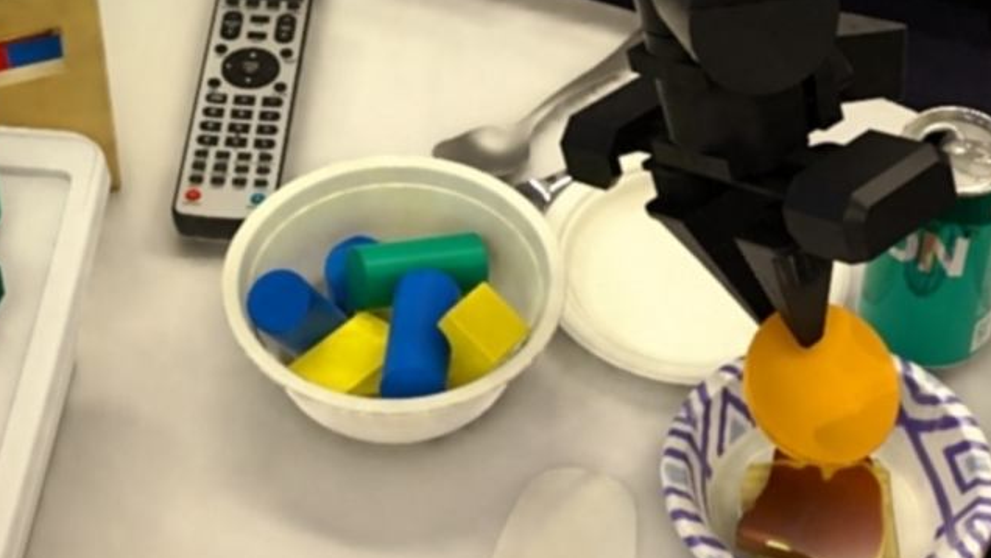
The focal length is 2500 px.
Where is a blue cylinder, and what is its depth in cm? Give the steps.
Pixel: (284, 306)
Opposite edges: (255, 280), (322, 340)
Size in the image = √((322 − 255)² + (340 − 280)²) = 90 px
Actual size ≈ 4.1 cm
Distance from the camera = focal length × actual size ÷ size in the image = 2500 × 4.1 ÷ 90 = 113.9 cm
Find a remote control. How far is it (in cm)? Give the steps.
Pixel: (256, 45)
Opposite edges: (199, 81), (295, 101)
Size in the image = √((295 − 199)² + (101 − 81)²) = 98 px
Actual size ≈ 5.0 cm
Distance from the camera = focal length × actual size ÷ size in the image = 2500 × 5.0 ÷ 98 = 127.6 cm
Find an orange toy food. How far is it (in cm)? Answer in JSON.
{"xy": [807, 388], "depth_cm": 105.4}
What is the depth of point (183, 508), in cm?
110.0
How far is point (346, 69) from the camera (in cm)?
130.2
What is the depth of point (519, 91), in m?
1.302
